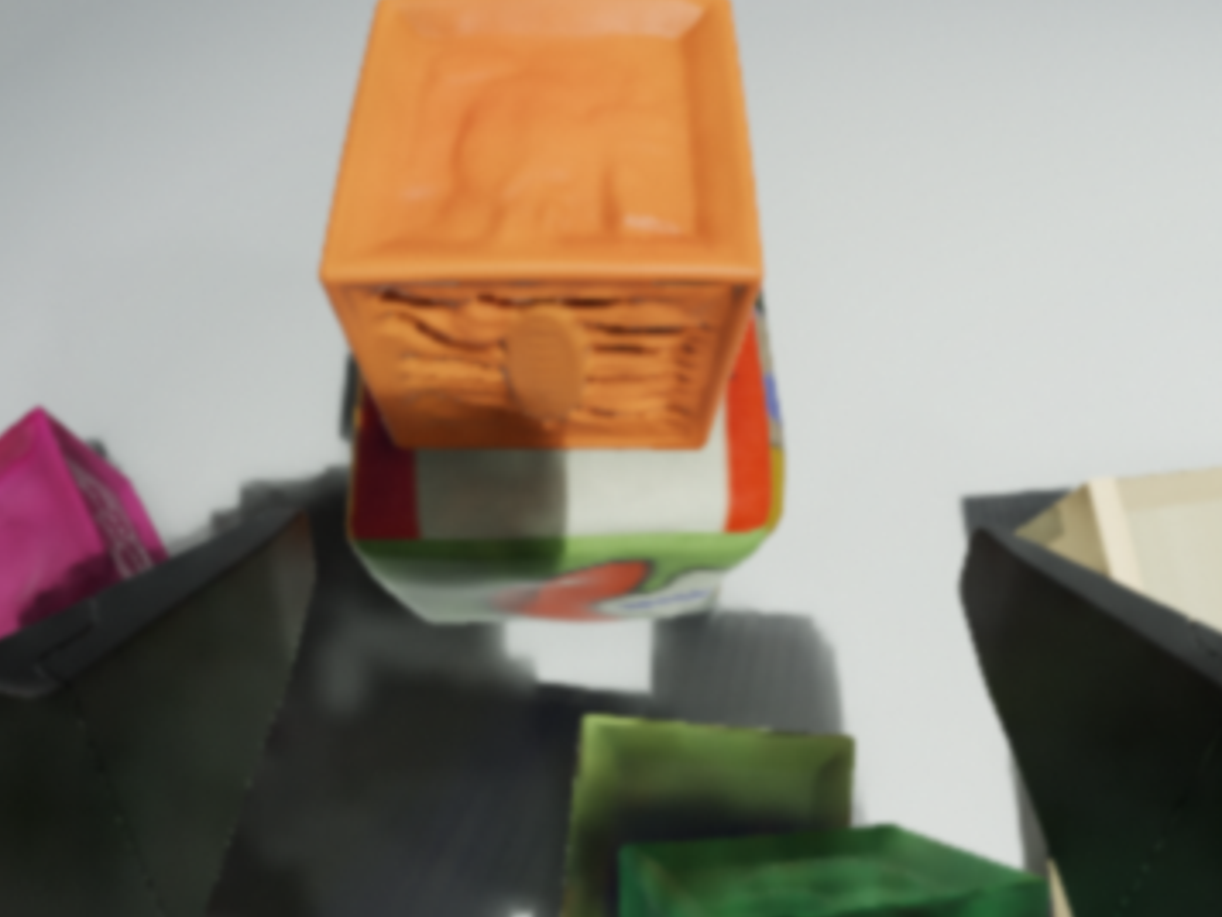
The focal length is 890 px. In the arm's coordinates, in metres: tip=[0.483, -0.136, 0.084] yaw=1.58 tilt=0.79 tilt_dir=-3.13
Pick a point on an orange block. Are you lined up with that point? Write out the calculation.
Orange block: at (598, 297)
Going straight down, the gripper lands at: (612, 679)
Offset right in the picture: about -0.008 m
Offset up in the picture: about 0.028 m
Picture right, in the arm's axes = (cos(yaw), sin(yaw)) = (cos(1.58), sin(1.58)) = (-0.009, 1.000)
Picture up, in the arm's axes = (-sin(yaw), cos(yaw)) = (-1.000, -0.009)
Move = offset right * picture right + offset up * picture up = -0.008 * (-0.009, 1.000) + 0.028 * (-1.000, -0.009) = (-0.028, -0.008) m
Goal = tip + move = (0.483, -0.136) + (-0.028, -0.008) = (0.455, -0.144) m
Distance to move = sqrt((-0.028)^2 + (-0.008)^2) = 0.029 m
Lined up (within 0.02 m)? 0.029 >= 0.02, so no
